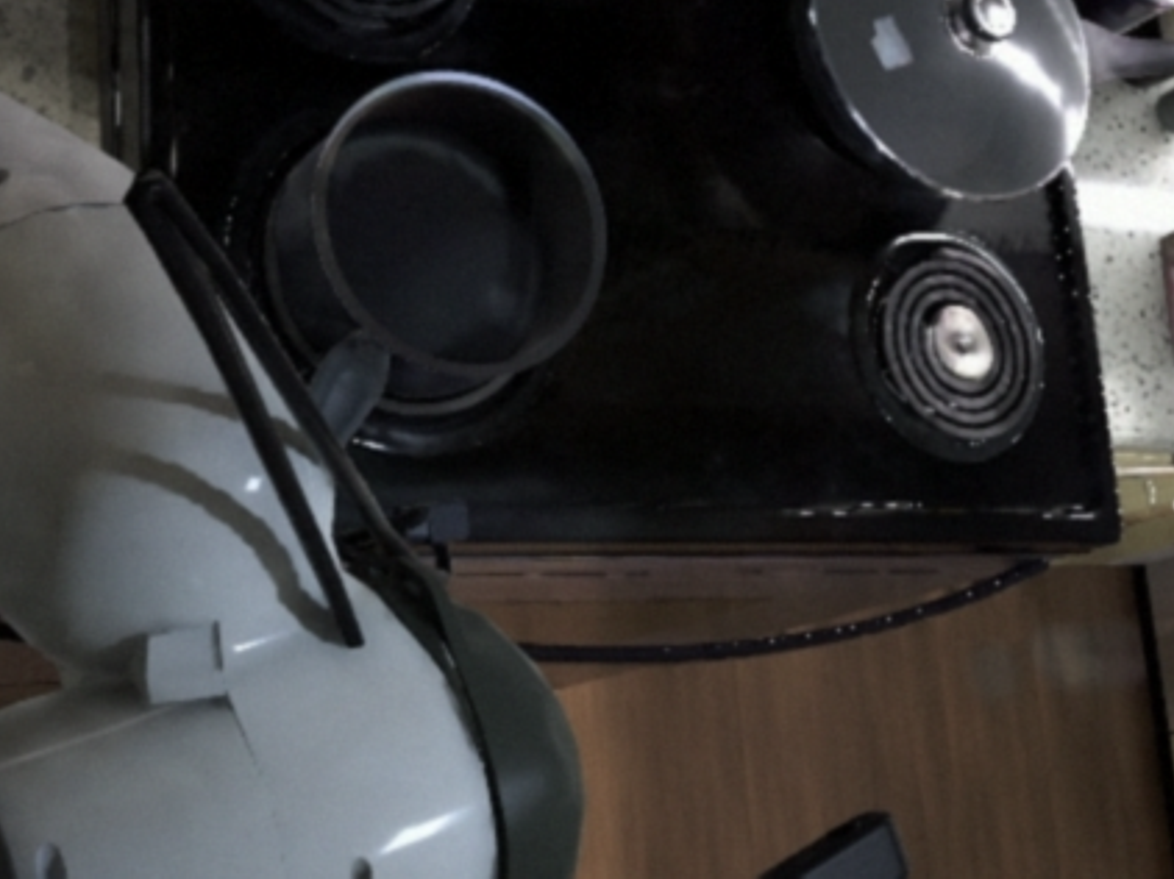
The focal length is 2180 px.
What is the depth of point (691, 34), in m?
1.576
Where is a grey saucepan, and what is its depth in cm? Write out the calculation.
Position in the image: (468, 204)
Edge pixels: (287, 297), (589, 168)
Apparent size = sqrt((589 - 287)**2 + (297 - 168)**2) = 328 px
Real size ~ 20.2 cm
Distance = focal length * real size / apparent size = 2180 * 20.2 / 328 = 134.3 cm
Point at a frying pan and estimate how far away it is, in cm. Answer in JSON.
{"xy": [1128, 51], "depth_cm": 173.9}
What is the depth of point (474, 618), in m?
0.634
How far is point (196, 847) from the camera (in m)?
0.546
